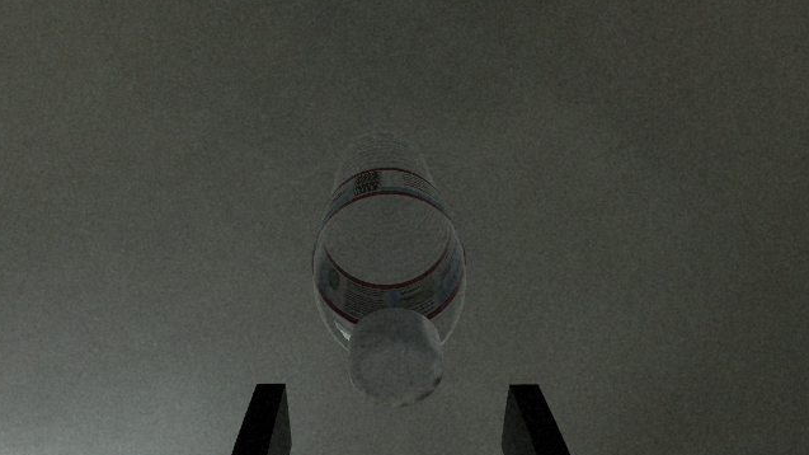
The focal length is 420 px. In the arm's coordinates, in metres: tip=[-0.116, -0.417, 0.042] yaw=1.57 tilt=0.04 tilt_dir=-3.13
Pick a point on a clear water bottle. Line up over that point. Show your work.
Clear water bottle: at (399, 216)
Where the gripper would land: (392, 369)
Offset right in the image ≈ 0.004 m
Offset up in the image ≈ 0.028 m
Image right, in the arm's axes = (cos(yaw), sin(yaw)) = (cos(1.57), sin(1.57)) = (0.001, 1.000)
Image up, in the arm's axes = (-sin(yaw), cos(yaw)) = (-1.000, 0.001)
Move = offset right * image right + offset up * image up = 0.004 * (0.001, 1.000) + 0.028 * (-1.000, 0.001) = (-0.028, 0.004) m
Goal = tip + move = (-0.116, -0.417) + (-0.028, 0.004) = (-0.144, -0.413) m
Length of the move = sqrt((-0.028)^2 + 0.004^2) = 0.028 m
Lined up already (within 0.02 m)? 0.028 >= 0.02, so no
